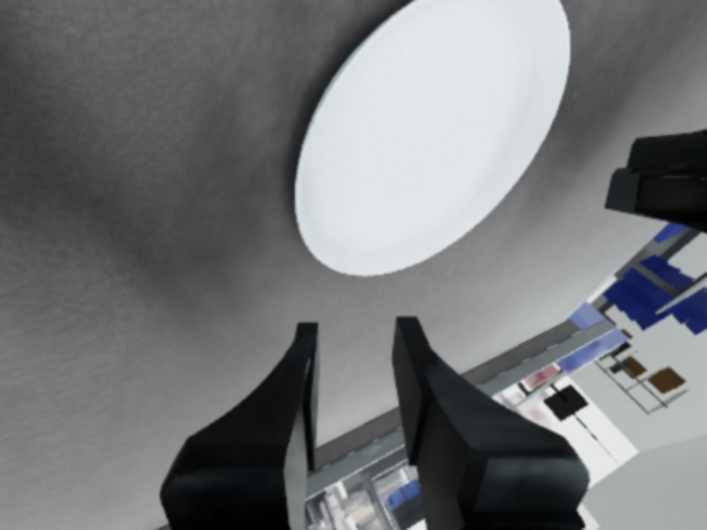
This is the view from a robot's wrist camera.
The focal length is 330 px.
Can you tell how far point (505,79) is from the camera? about 216 millimeters
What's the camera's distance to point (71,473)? about 317 millimeters
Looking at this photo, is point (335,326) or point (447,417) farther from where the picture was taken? point (335,326)
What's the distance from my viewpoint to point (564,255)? about 551 millimeters
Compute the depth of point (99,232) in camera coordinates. about 161 millimeters
